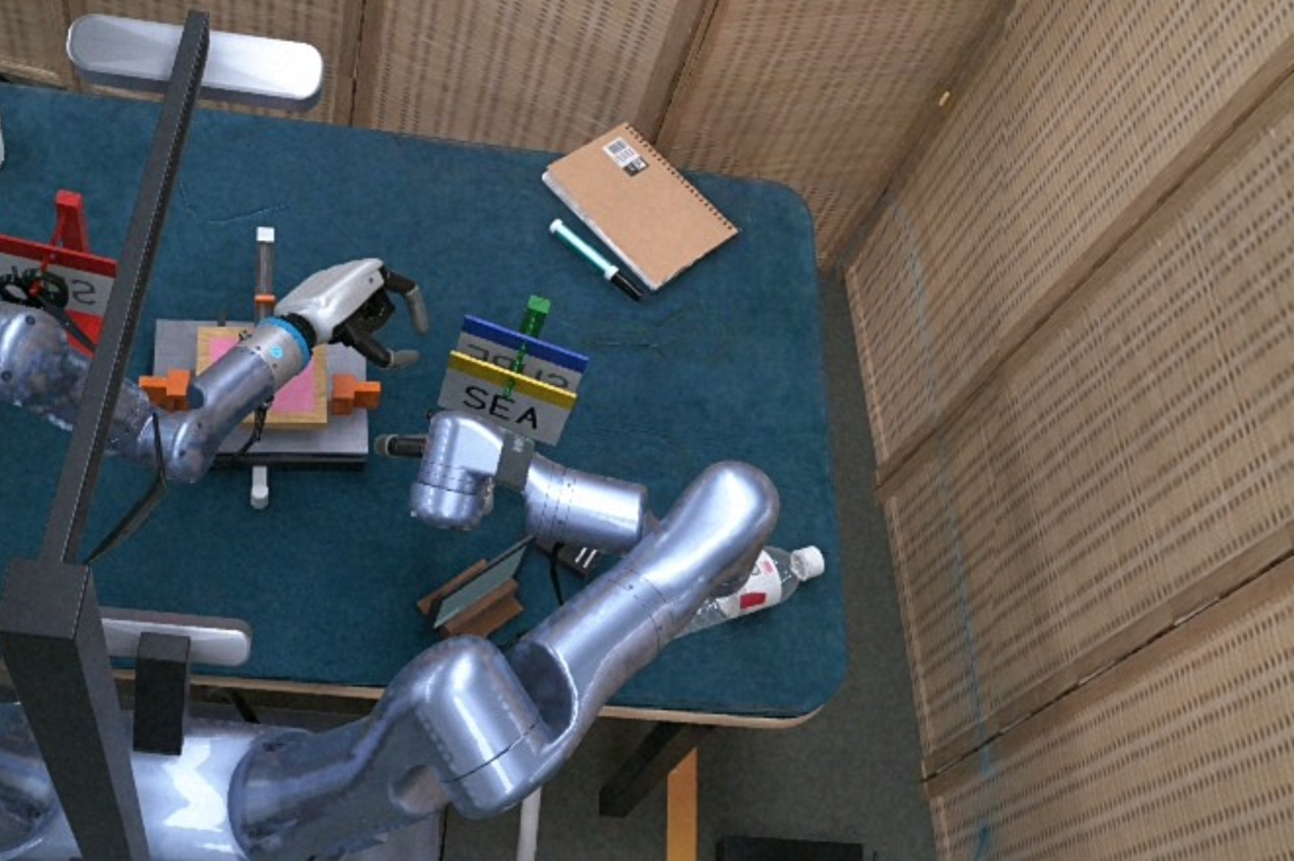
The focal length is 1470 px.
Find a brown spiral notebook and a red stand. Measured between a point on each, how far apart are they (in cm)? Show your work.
Brown spiral notebook: at (670, 216), depth: about 183.4 cm
Red stand: at (77, 229), depth: about 149.5 cm
Offset in the image plane: about 63.7 cm
Depth offset = 183.4 - 149.5 = 33.9 cm
Straight-line distance = sqrt(offset in the image plane^2 + depth offset^2) = sqrt(63.7^2 + 33.9^2) = 72.2 cm
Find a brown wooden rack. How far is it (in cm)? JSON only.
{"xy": [476, 619], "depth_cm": 152.4}
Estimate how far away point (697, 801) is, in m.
2.252
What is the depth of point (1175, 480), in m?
1.728
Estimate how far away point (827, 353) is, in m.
2.706
